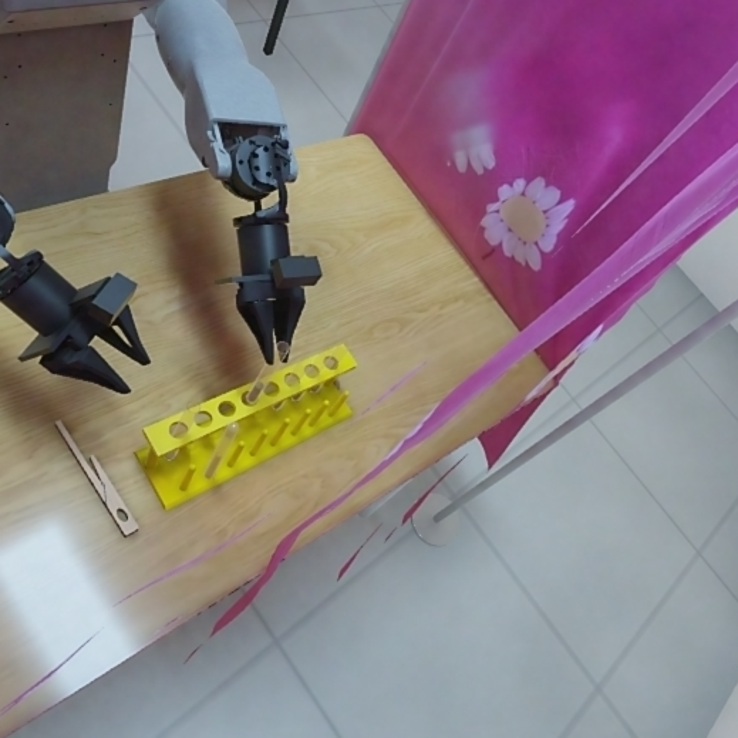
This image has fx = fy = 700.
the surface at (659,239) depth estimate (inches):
23
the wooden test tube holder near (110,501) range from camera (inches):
34
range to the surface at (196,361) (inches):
39
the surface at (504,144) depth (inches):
43
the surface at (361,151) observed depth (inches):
52
